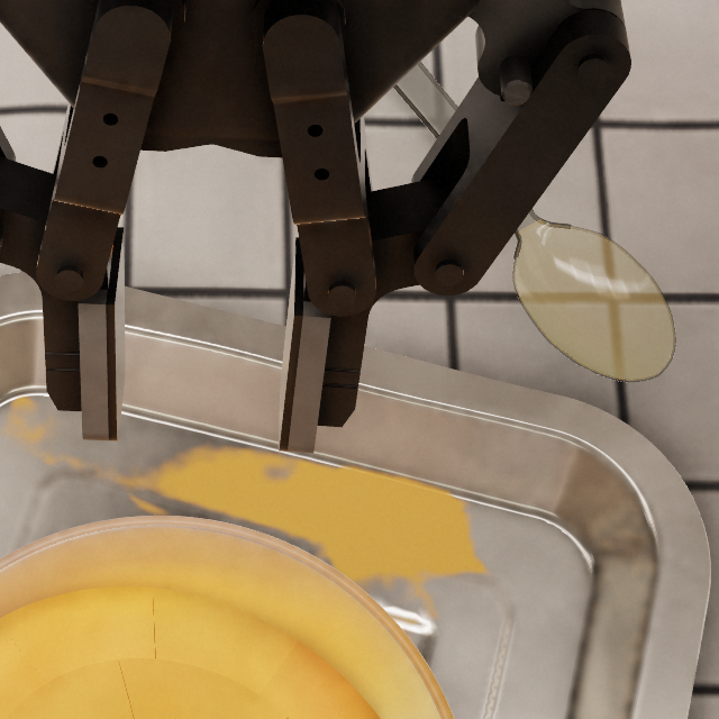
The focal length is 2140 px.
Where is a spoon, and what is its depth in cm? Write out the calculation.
Pixel: (595, 319)
Opposite edges: (516, 244), (671, 360)
Apparent size = sqrt((671 - 516)^2 + (360 - 244)^2) = 194 px
True size: about 4.6 cm
Depth = focal length * true size / apparent size = 2140 * 4.6 / 194 = 50.7 cm
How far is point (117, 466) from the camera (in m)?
0.485
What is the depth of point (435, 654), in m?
0.465
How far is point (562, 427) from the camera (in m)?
0.473
